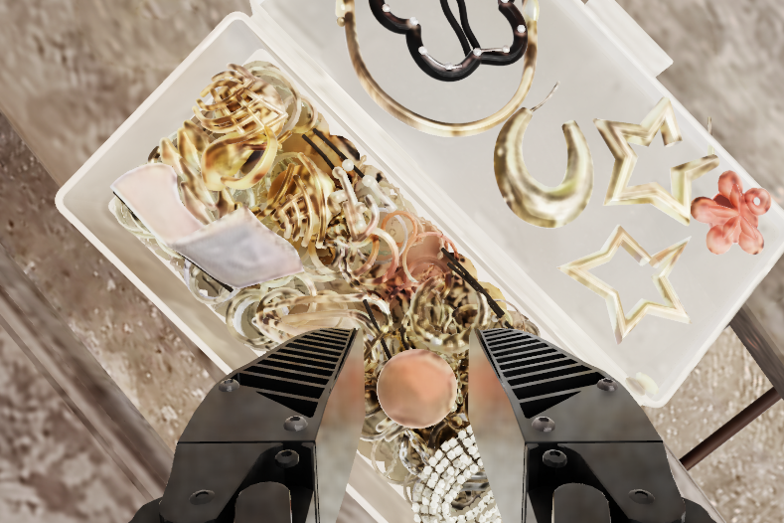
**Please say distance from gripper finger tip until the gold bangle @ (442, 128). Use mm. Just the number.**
63

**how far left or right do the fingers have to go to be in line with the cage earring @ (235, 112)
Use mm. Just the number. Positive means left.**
48

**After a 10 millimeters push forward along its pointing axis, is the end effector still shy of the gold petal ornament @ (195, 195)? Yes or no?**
Yes.

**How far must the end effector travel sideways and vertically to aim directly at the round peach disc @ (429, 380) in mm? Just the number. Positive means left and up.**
(-4, -8)

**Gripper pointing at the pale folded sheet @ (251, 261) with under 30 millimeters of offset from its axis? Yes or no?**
No.

